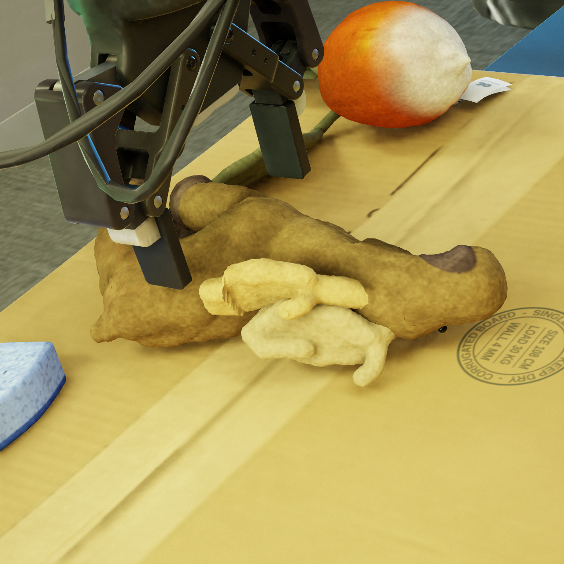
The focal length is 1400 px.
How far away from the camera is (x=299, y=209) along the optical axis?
0.724 meters

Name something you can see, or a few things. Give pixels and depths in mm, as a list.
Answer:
- brown plush animal (269, 292): 569 mm
- radish plush (403, 56): 714 mm

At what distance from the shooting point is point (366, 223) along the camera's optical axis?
0.693 meters

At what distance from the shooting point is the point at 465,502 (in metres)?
0.503

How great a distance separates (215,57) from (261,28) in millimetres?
196

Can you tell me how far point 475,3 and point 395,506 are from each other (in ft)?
6.086

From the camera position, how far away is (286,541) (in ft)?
1.670

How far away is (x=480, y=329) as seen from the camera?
590 millimetres

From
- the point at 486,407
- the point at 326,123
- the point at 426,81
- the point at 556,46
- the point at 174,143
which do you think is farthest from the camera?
the point at 556,46

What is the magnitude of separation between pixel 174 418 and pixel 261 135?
0.454 ft

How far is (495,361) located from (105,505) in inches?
6.60

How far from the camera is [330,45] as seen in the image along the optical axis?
740 millimetres

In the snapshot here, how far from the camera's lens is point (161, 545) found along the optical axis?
0.524 m

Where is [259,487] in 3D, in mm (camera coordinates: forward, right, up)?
(538, -9, -79)

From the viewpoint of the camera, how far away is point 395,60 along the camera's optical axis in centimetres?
71.6

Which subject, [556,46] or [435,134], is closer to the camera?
[435,134]

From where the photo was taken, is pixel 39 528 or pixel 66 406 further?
pixel 66 406

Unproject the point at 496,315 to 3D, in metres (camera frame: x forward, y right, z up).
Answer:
(0.596, 0.092, -0.014)
